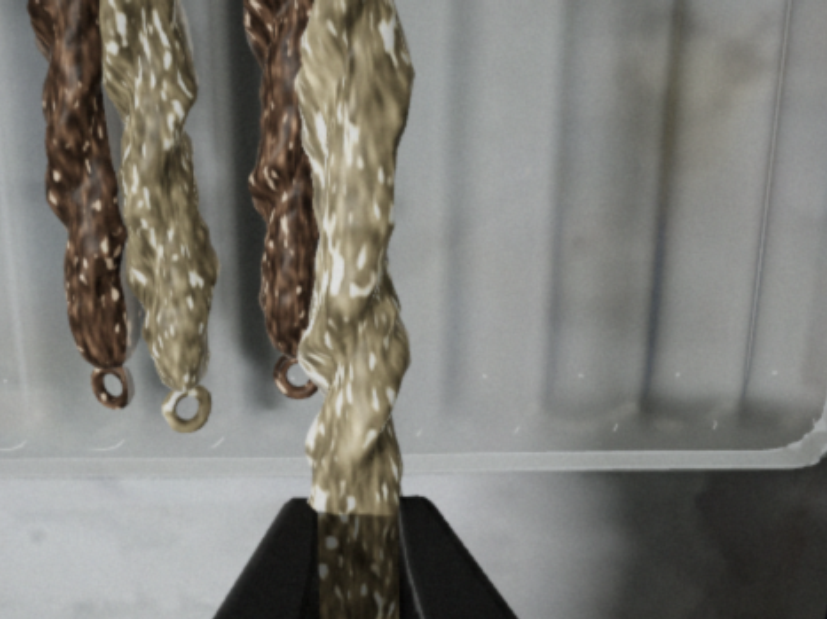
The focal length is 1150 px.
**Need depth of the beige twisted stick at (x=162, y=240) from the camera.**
148 millimeters

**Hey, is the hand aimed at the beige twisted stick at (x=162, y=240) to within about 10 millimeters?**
No

